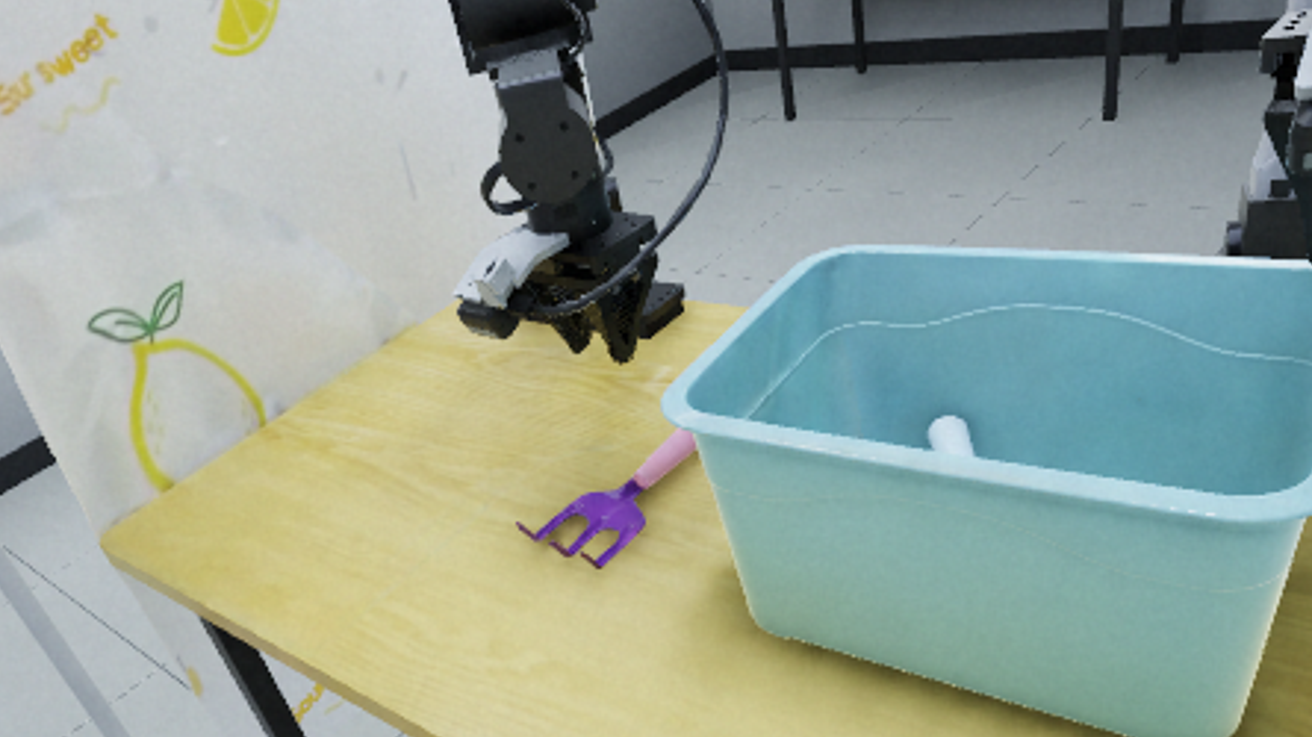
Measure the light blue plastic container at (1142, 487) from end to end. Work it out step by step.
Actual span: about 31.8 cm
Edge pixels: (710, 345), (1306, 521)
Span in pixels = sqrt((1306 - 710)^2 + (521 - 345)^2) = 621 px
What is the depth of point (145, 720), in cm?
195.9
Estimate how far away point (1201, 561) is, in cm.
45.2
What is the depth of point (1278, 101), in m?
0.429
